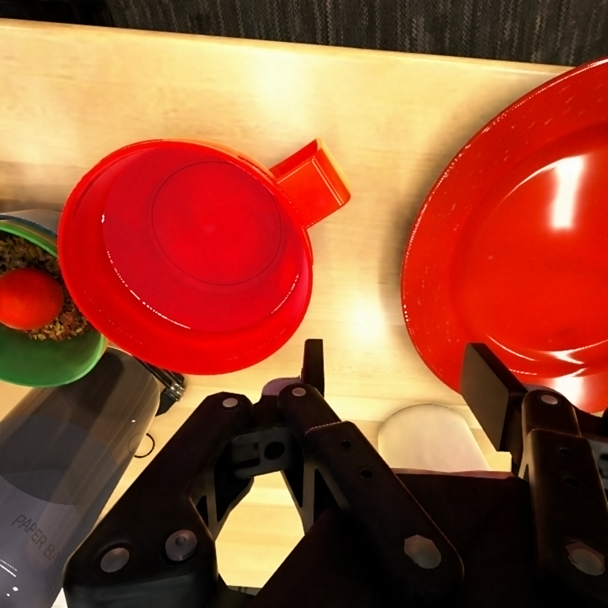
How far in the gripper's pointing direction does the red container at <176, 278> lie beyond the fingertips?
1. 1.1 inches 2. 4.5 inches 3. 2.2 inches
2. 4.5 inches
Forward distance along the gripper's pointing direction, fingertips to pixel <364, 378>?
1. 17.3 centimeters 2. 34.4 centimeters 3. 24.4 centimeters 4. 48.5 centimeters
1. 17.3 centimeters
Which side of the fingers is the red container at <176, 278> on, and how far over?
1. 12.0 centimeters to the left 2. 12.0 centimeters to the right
1. 12.0 centimeters to the left
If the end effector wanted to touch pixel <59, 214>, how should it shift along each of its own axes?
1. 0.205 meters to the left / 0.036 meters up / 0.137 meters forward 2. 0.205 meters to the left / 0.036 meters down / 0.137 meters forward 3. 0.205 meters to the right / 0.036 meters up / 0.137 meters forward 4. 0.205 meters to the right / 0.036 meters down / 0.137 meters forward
1. 0.205 meters to the left / 0.036 meters up / 0.137 meters forward
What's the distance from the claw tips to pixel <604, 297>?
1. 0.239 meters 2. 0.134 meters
1. 0.239 meters
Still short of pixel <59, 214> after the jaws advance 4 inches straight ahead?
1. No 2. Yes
2. Yes
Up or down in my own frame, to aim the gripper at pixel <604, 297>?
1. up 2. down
2. down
